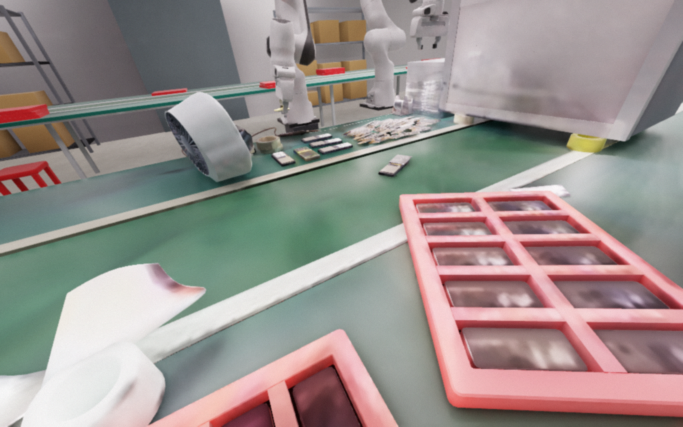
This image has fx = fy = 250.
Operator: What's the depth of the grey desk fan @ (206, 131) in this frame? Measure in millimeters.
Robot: Depth: 646 mm.
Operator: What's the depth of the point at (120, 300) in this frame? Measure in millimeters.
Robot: Depth: 265 mm.
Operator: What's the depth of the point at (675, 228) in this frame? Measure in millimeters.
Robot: Depth: 455 mm.
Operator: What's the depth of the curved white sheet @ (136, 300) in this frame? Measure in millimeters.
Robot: Depth: 273 mm.
